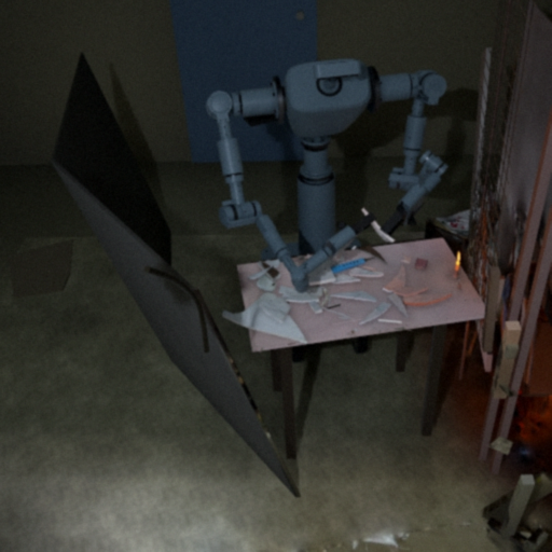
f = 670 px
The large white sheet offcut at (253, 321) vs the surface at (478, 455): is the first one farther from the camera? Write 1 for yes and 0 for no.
0
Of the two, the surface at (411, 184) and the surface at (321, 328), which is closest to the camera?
The surface at (321, 328), I think.
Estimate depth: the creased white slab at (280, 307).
I'd say 2.34 m.
